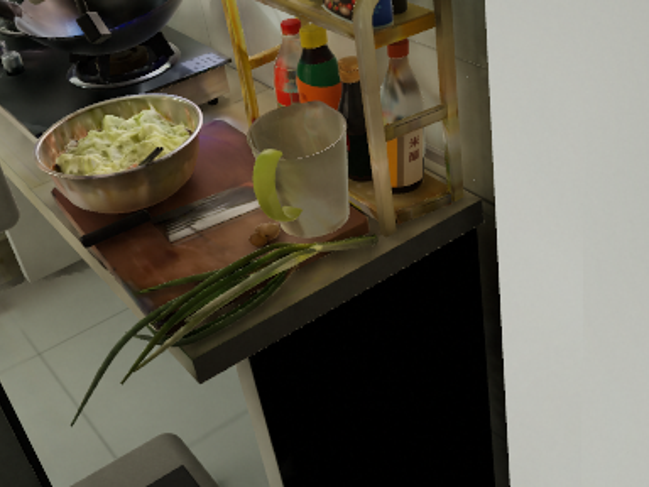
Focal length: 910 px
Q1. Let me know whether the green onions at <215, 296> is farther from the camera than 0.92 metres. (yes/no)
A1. yes

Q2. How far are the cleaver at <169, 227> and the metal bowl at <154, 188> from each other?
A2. 0.07 metres

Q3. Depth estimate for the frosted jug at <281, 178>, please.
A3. 1.26 metres

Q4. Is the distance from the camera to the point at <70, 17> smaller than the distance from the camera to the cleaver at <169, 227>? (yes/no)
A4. no

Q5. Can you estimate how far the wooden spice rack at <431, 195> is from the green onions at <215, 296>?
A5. 0.38 metres

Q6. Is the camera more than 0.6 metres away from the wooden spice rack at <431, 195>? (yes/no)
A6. yes

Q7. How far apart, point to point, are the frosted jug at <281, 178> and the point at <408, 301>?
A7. 0.30 metres

